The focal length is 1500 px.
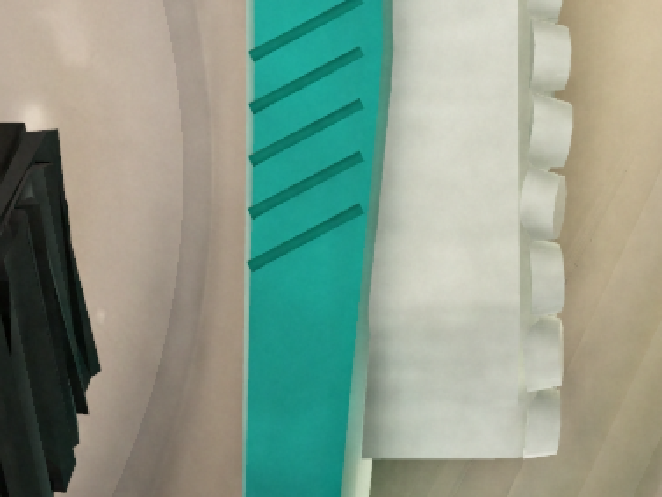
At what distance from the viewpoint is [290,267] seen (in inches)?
5.05

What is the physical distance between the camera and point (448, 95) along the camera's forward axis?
0.131 metres

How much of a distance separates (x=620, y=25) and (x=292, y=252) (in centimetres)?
6.3

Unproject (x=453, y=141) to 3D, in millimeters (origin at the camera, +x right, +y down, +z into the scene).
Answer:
(11, -9, 131)

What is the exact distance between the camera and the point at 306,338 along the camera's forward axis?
12.7 centimetres

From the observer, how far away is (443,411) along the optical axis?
135mm

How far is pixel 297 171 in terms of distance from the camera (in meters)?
0.129

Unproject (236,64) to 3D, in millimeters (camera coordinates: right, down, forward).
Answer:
(-15, -29, 240)

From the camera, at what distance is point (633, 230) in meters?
0.173

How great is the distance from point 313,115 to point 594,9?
5.7cm

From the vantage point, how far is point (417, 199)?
0.131m

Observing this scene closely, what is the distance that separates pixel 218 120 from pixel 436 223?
16.6 cm

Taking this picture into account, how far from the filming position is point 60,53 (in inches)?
15.31

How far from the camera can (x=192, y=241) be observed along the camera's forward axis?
0.360 m

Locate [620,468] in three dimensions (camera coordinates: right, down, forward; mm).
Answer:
(32, 24, 166)

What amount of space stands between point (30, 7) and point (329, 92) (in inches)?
10.89

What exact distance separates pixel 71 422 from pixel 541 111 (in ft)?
0.169
